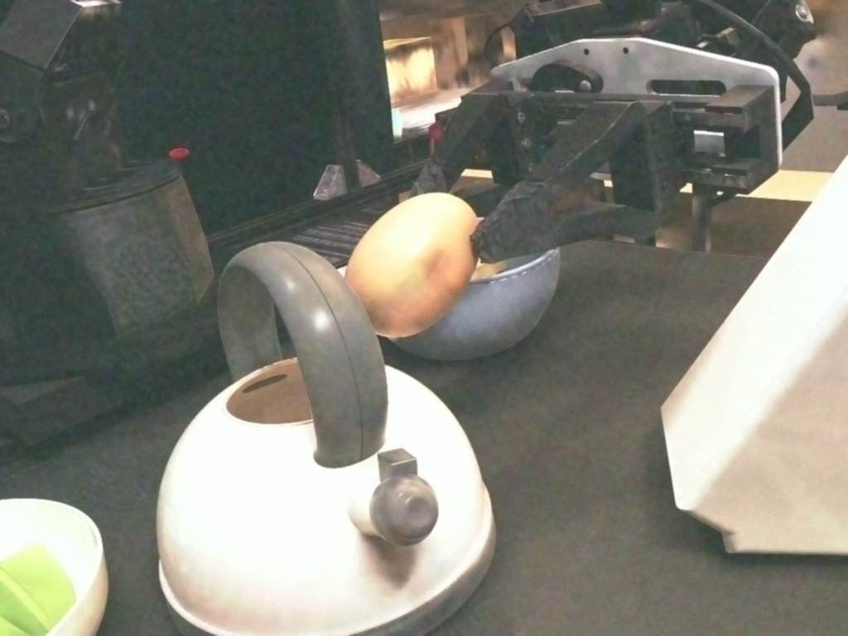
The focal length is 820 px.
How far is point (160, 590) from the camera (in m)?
0.309
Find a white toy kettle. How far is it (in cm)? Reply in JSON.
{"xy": [361, 508], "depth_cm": 24.7}
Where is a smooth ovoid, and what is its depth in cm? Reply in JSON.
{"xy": [399, 301], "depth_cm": 28.9}
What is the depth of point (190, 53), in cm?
69.4
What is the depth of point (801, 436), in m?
0.258
